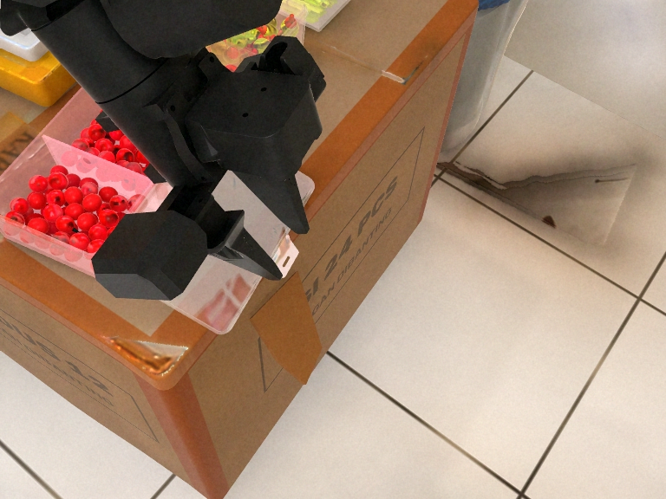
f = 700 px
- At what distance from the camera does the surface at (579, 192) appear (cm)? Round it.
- 96 cm
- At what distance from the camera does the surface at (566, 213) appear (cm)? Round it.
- 94 cm
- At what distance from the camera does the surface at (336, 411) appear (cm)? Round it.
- 78 cm
